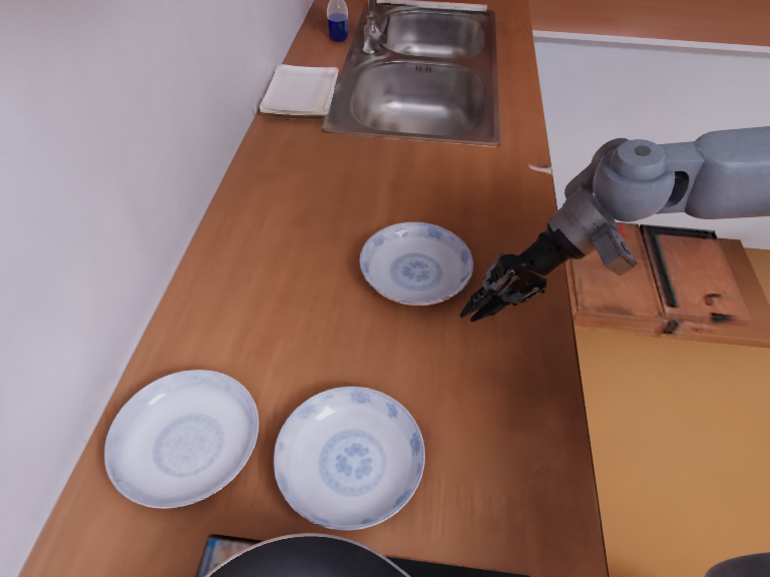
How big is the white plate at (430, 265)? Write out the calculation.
Real size ≈ 20.1 cm
Opposite edges: (360, 263), (472, 263)
Size in pixels = 472 - 360 = 112 px
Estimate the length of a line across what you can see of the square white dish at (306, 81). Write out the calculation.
Real size ≈ 16.3 cm
Opposite edges: (267, 87), (332, 91)
Size in pixels = sqrt((332 - 267)^2 + (91 - 87)^2) = 65 px
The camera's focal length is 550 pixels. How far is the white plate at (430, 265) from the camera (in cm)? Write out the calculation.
Distance = focal length * real size / size in pixels = 550 * 20.1 / 112 = 98.7 cm
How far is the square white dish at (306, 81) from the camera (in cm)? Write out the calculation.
Distance = focal length * real size / size in pixels = 550 * 16.3 / 65 = 137.9 cm
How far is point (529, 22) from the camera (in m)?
1.744
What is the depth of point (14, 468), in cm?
64.2
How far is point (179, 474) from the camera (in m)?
0.744
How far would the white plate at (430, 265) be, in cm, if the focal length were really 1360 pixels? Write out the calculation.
Distance = focal length * real size / size in pixels = 1360 * 20.1 / 112 = 244.1 cm
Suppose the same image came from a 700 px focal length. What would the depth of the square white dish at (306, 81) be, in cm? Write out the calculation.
Distance = focal length * real size / size in pixels = 700 * 16.3 / 65 = 175.5 cm
